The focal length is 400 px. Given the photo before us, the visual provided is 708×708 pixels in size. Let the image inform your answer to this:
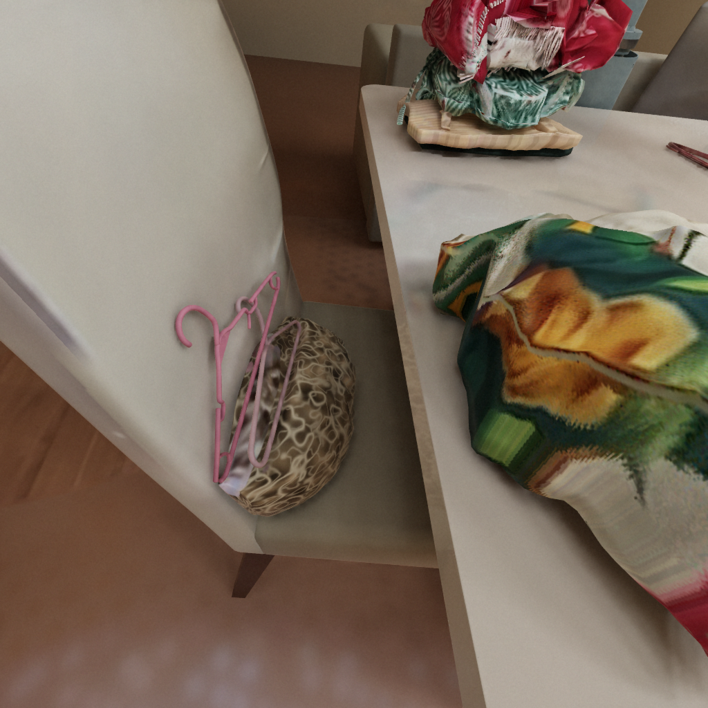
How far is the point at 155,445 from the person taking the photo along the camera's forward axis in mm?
315

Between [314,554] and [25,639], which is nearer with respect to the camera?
[314,554]

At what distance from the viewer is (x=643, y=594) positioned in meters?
0.188

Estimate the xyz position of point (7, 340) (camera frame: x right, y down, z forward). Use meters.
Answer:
(-0.211, -0.008, 0.245)

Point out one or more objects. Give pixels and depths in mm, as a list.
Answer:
- dusky pink hanger [284,387]: 484 mm

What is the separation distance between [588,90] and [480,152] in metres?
0.441

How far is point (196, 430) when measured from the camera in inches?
14.15

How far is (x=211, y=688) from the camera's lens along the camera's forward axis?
2.416ft

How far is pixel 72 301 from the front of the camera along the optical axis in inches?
9.47

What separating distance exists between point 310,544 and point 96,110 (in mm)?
478

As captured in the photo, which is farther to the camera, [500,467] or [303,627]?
[303,627]

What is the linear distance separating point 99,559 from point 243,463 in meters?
0.700

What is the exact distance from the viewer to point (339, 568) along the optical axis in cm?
89.4

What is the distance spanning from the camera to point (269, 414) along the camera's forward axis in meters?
0.448

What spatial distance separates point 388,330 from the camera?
2.452ft

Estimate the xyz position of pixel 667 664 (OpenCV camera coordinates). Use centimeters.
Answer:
(13.3, 13.2, 17.0)

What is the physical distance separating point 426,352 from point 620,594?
0.540ft

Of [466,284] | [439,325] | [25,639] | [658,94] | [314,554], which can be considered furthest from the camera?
[658,94]
